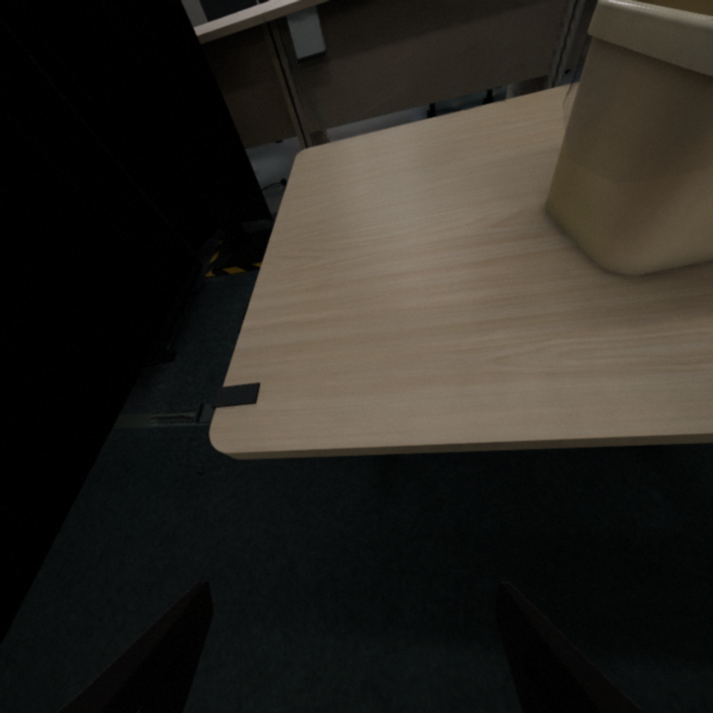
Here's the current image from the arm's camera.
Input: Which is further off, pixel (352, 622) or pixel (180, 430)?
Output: It would be pixel (180, 430).
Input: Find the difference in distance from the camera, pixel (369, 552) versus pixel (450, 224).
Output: It's 34.9 cm deeper.
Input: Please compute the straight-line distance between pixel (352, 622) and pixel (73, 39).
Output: approx 198.4 cm
